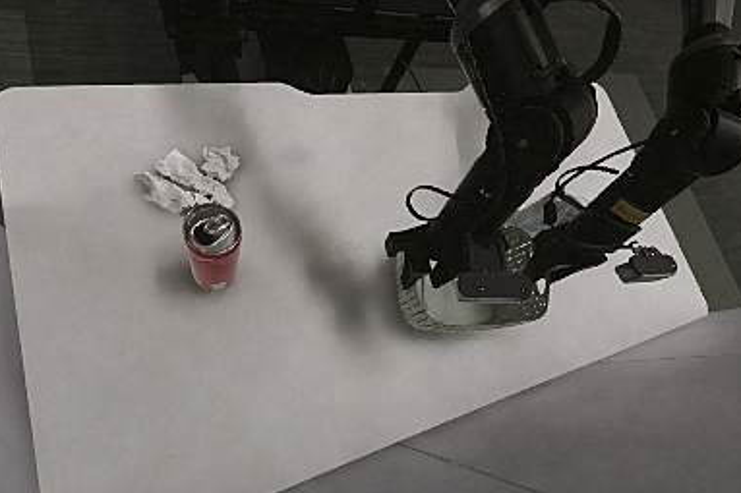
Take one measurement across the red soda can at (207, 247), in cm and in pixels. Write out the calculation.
Physical span ≈ 5.1 cm
Edge pixels: (186, 247), (239, 247)
Span in pixels = 239 - 186 = 53 px
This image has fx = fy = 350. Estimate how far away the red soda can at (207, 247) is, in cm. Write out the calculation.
Depth = focal length * physical span / span in pixels = 350 * 5.1 / 53 = 33.7 cm
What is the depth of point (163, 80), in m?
1.345
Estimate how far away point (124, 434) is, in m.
0.406
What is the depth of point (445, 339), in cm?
55.8
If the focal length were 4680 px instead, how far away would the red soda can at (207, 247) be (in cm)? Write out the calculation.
Depth = focal length * physical span / span in pixels = 4680 * 5.1 / 53 = 450.3 cm
